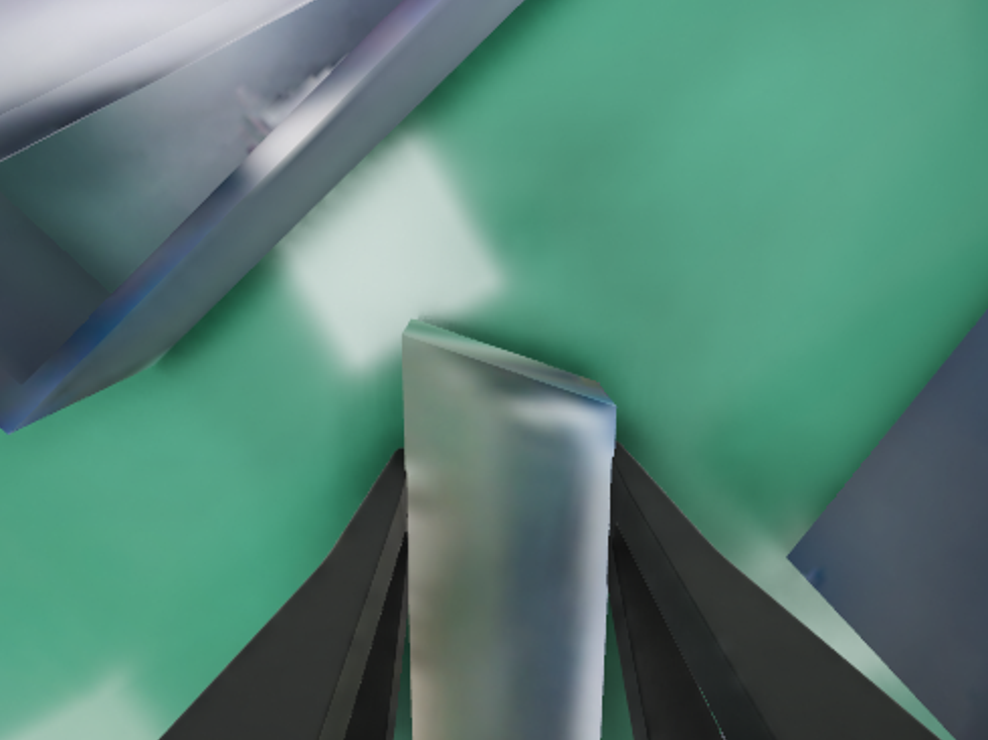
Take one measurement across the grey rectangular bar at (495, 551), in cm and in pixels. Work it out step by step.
Real size ≈ 3.7 cm
Opposite edges: (408, 551), (608, 551)
Size in pixels = 608 − 408 = 200 px
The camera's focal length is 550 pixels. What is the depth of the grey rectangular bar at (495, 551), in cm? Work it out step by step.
Distance = focal length × real size / size in pixels = 550 × 3.7 / 200 = 10.2 cm
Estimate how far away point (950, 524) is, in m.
0.096
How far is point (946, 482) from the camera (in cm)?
10.1
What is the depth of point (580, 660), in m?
0.105
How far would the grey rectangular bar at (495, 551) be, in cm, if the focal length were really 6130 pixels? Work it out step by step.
Distance = focal length × real size / size in pixels = 6130 × 3.7 / 200 = 113.4 cm
